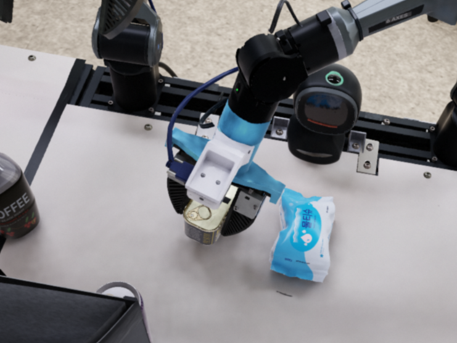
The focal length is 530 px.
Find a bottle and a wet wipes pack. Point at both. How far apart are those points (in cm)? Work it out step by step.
Bottle: at (15, 209), depth ≈ 70.2 cm
Wet wipes pack: at (310, 224), depth ≈ 76.0 cm
Offset across the image ≈ 39.2 cm
Depth offset = 76.0 − 70.2 = 5.8 cm
Total distance = √(offset across the image² + depth offset²) = √(39.2² + 5.8²) = 39.6 cm
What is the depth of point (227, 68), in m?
2.130
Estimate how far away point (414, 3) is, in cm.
57.9
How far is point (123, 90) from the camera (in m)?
0.878
